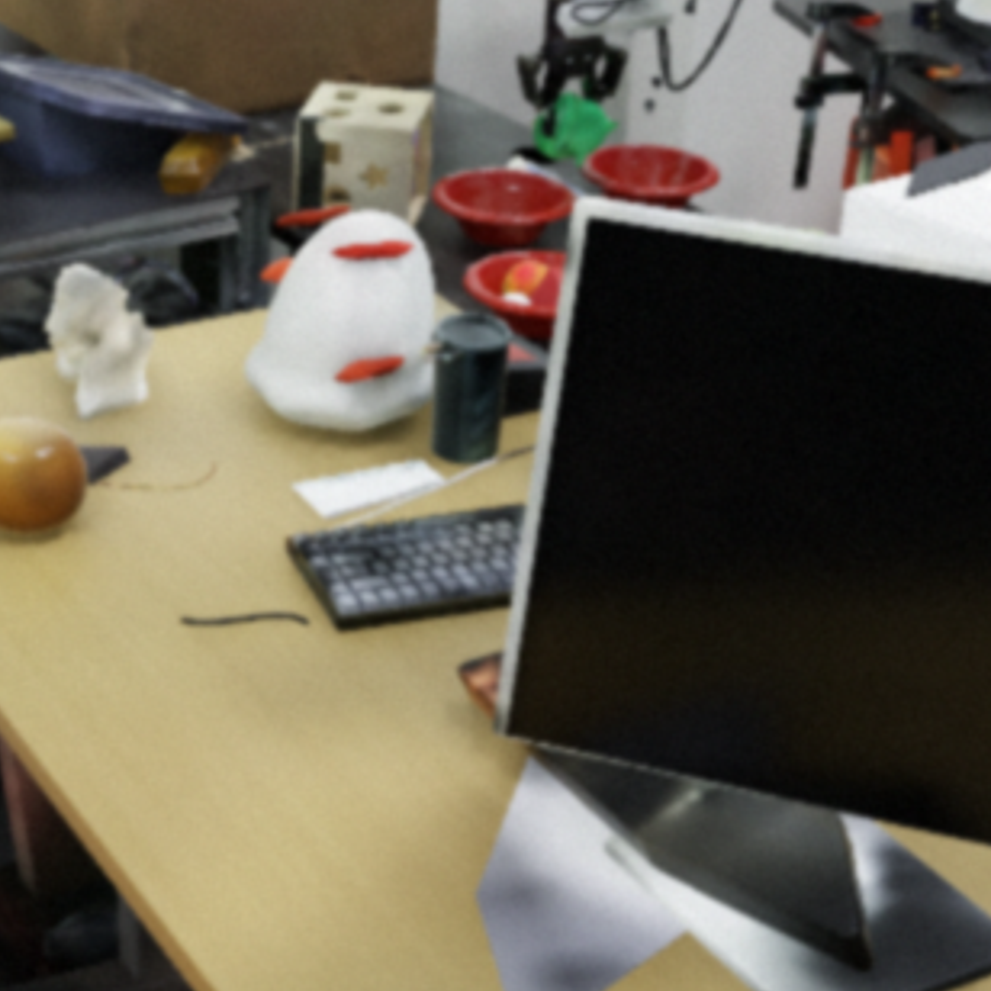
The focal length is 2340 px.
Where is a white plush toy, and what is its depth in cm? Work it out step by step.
Position in the image: (336, 355)
Edge pixels: (330, 427), (365, 212)
Apparent size = sqrt((365 - 330)^2 + (427 - 212)^2) = 218 px
Real size ≈ 21.1 cm
Distance from the camera = focal length * real size / apparent size = 2340 * 21.1 / 218 = 226.5 cm
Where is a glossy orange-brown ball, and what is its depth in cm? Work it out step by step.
Position in the image: (8, 490)
Edge pixels: (25, 419), (25, 534)
Apparent size = 534 - 419 = 115 px
Real size ≈ 10.7 cm
Distance from the camera = focal length * real size / apparent size = 2340 * 10.7 / 115 = 217.7 cm
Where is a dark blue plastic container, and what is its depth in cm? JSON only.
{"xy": [65, 91], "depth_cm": 267.4}
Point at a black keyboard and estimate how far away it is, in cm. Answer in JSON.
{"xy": [352, 583], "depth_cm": 203.8}
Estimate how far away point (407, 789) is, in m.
1.81
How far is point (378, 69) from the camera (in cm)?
330.3
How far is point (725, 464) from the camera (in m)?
1.60
